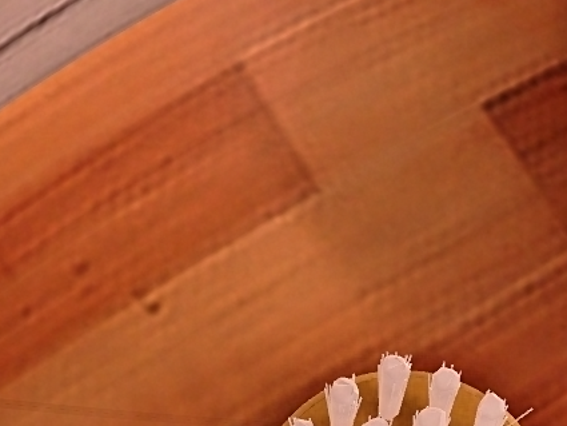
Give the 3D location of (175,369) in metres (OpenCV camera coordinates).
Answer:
(-0.017, 0.024, 0.109)

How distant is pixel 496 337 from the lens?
103 millimetres

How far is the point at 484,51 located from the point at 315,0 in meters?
0.03

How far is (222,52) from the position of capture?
0.411 ft

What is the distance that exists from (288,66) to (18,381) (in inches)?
2.79

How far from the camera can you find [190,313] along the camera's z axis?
111 millimetres

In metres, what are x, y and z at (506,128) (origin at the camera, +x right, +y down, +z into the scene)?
(0.037, -0.015, 0.113)

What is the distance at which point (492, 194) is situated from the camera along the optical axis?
11.0cm

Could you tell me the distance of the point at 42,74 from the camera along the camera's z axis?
0.13 metres

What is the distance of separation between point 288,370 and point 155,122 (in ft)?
0.16

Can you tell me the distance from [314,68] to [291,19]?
12 millimetres

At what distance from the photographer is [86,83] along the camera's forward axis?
0.419 ft

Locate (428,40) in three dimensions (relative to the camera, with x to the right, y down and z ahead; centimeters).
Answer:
(2.5, -3.1, 12.1)

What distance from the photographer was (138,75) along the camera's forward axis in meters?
0.13

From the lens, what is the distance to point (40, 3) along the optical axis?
0.11 meters

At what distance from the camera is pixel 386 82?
119 mm
